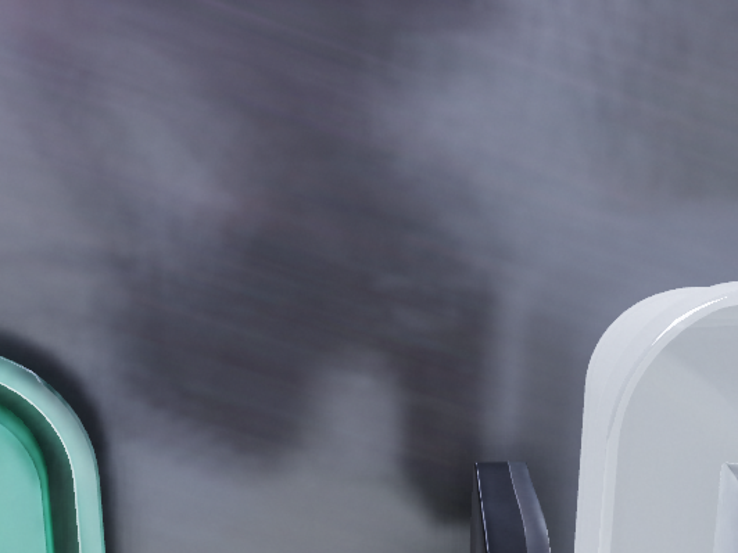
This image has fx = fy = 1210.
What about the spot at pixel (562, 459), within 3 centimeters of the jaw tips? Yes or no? yes
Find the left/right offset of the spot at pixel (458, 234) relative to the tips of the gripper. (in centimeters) left 2 centimeters
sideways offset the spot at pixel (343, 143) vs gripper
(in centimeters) left 4 centimeters
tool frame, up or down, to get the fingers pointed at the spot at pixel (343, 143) up
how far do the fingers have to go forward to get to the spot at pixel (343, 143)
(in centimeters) roughly 1 centimeter
